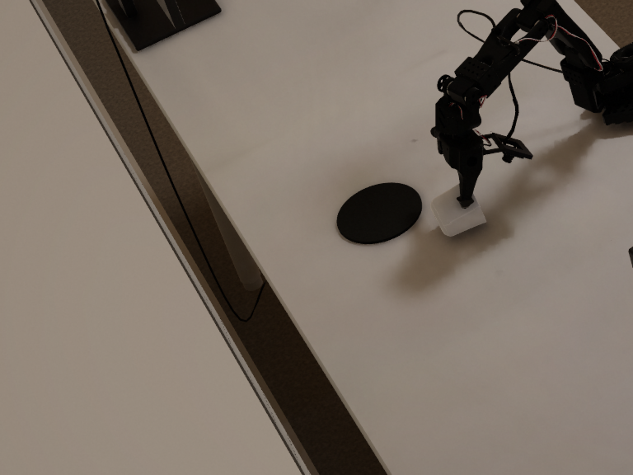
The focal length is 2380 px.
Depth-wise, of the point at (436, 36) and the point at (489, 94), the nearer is the point at (489, 94).
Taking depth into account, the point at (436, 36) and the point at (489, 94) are 0.48 metres apart.
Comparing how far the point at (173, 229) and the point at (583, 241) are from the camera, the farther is the point at (173, 229).
